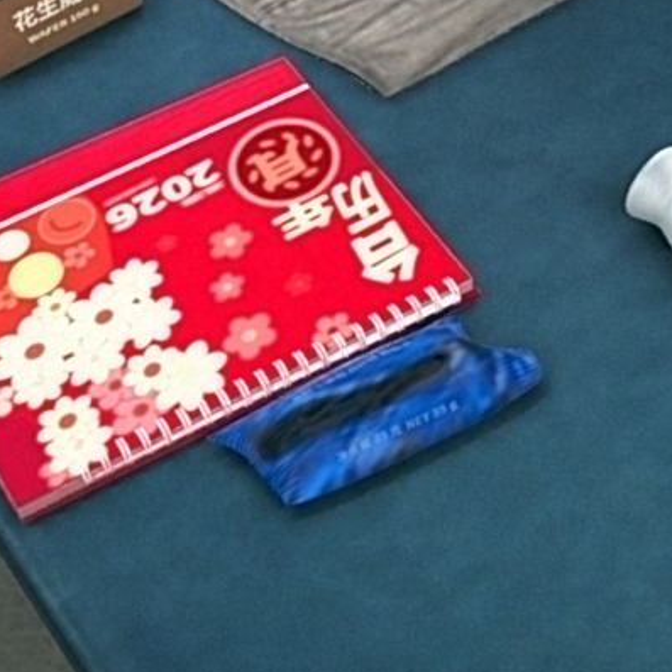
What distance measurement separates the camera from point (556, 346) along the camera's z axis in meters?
0.742

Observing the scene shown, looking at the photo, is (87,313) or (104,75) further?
(104,75)

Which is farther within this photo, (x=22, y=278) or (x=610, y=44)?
(x=610, y=44)

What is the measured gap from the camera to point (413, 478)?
707 mm

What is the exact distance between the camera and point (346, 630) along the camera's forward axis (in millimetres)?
669

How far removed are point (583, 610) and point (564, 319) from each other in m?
0.134

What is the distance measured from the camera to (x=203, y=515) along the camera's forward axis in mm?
703

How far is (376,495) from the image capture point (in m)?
0.704

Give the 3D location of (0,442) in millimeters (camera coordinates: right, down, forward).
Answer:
(-133, 42, 717)

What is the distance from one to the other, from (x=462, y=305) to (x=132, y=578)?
0.591 ft

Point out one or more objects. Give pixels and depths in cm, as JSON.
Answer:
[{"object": "red desk calendar", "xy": [207, 324], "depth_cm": 74.7}, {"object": "blue packet", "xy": [410, 408], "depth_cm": 70.7}]

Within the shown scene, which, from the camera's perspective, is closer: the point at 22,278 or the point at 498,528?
the point at 498,528

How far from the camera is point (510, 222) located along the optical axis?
0.784m

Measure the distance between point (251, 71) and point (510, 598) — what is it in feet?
0.982

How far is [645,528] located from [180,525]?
176 mm

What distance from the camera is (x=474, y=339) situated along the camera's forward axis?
747 millimetres

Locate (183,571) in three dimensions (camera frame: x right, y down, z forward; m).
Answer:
(-0.058, 0.089, 0.689)

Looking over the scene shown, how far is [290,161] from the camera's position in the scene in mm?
800
